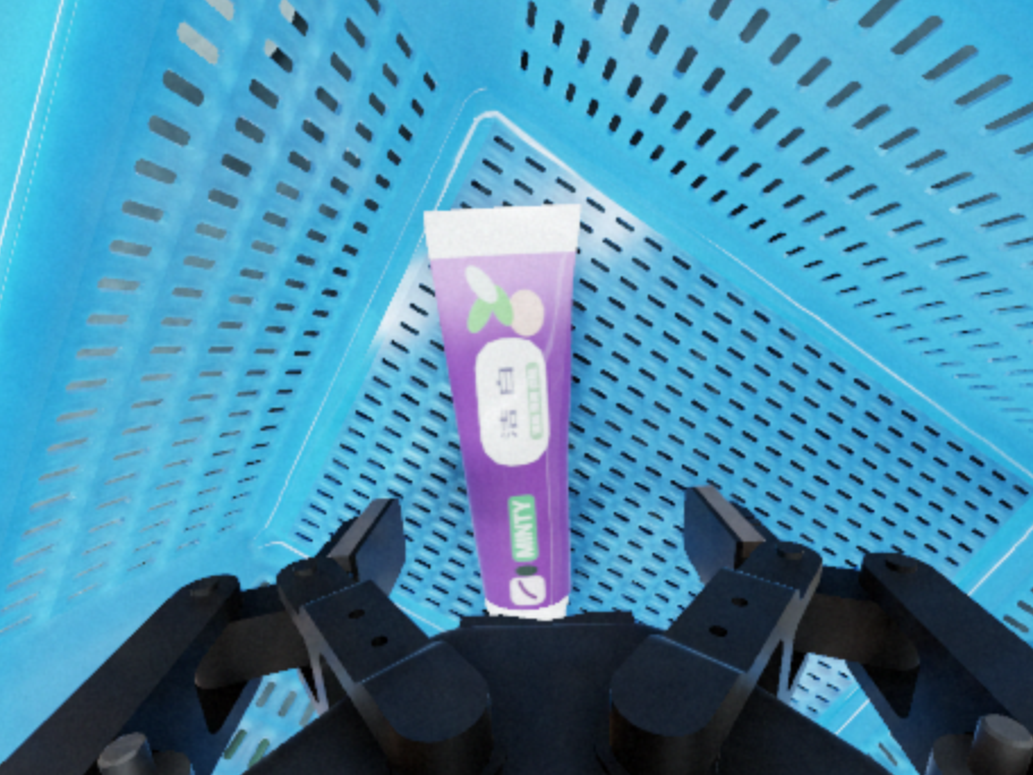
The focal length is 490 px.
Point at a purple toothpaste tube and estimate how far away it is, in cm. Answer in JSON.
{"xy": [519, 515], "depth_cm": 17.0}
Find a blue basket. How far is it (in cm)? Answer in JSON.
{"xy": [55, 168], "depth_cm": 7.3}
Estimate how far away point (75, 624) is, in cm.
13.7
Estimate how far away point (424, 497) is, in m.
0.199
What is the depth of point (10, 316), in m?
0.079
